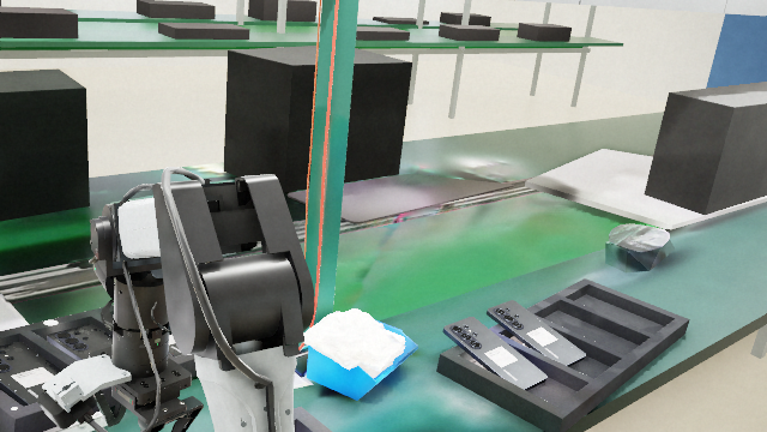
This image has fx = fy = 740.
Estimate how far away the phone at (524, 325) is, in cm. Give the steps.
Physical span ≈ 16.9 cm
Edges: (497, 305), (575, 363)
Span in the image = √((575 − 497)² + (363 − 305)²) = 97 px
Depth = focal length × physical span / span in the image = 740 × 16.9 / 97 = 128.9 cm
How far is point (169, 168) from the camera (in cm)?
49.9
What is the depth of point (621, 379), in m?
1.186
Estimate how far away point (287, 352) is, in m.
0.525
